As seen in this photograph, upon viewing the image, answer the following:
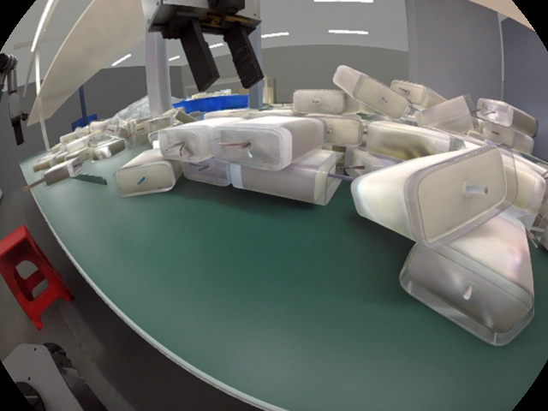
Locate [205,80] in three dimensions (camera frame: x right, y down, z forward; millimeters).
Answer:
(-65, -119, 175)

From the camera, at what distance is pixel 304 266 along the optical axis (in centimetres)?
6.5

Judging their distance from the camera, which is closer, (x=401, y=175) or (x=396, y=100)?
(x=401, y=175)

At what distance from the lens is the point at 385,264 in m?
0.063

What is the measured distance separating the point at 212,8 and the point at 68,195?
9.30 inches

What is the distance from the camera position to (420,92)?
0.407ft

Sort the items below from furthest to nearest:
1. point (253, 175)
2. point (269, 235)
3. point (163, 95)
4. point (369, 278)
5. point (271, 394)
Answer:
point (163, 95) → point (253, 175) → point (269, 235) → point (369, 278) → point (271, 394)

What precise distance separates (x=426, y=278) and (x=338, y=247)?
0.032 metres

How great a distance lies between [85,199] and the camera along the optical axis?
0.118 metres

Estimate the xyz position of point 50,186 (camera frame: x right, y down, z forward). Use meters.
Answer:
(-0.270, -0.023, 0.160)

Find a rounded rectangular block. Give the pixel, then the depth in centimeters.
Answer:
(404,142), 9.3 centimeters

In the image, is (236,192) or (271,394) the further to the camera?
(236,192)

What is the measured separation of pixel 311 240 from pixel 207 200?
58 millimetres

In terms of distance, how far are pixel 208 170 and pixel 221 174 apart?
1.1cm

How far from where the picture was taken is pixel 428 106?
4.99 inches

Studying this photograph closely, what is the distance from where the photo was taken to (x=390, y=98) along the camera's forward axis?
11.1 centimetres

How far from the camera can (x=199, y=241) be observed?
78 mm

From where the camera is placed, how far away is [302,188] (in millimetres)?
94
